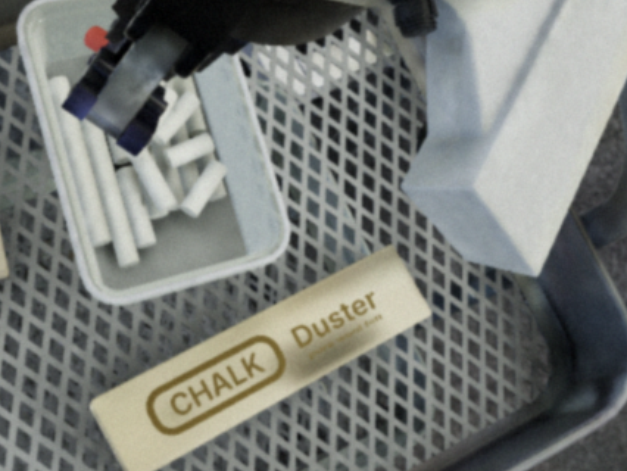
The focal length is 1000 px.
Measured from the camera, point column 252, row 61 is 49.8 centimeters away.
From the lens, the board rubber at column 278, row 361 is about 43.4 centimeters away.
Of point column 446, row 142 and point column 43, row 167, the camera is closer to point column 446, row 142.
